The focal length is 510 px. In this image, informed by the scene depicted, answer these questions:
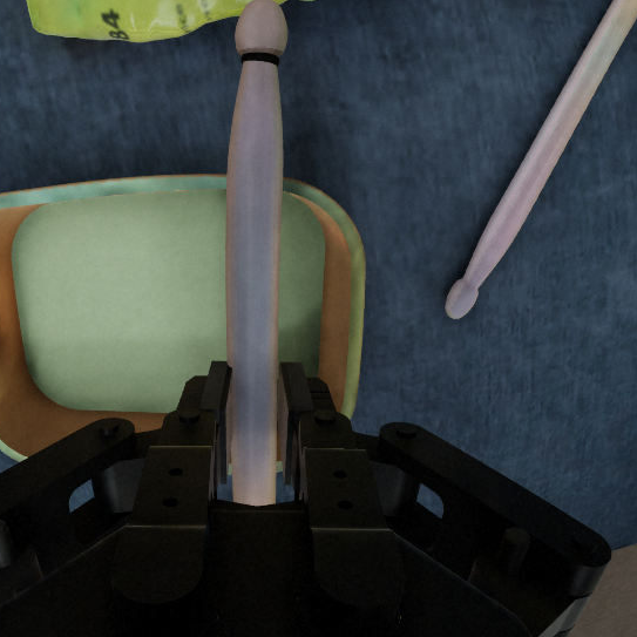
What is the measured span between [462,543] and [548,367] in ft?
0.67

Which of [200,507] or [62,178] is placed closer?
[200,507]

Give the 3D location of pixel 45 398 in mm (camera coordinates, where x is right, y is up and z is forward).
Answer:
(-141, -38, 235)

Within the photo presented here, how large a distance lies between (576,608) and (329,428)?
6.5 centimetres

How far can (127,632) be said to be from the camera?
0.173 feet

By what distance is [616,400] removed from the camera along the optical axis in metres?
0.28

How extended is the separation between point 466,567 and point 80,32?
0.21 metres

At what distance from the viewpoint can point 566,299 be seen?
25.8 cm

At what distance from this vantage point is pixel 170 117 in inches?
8.38

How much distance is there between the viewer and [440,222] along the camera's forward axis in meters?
0.24

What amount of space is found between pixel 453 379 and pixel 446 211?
8.7 cm

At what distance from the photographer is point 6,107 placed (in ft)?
0.65

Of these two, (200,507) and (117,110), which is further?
(117,110)

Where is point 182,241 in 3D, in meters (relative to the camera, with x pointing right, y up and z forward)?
(-0.061, 0.036, 0.226)

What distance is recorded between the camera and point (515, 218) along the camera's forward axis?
0.23 meters

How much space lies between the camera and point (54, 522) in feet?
0.27

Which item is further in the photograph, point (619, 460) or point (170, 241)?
point (619, 460)

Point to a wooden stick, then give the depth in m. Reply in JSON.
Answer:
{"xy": [248, 330], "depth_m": 0.141}
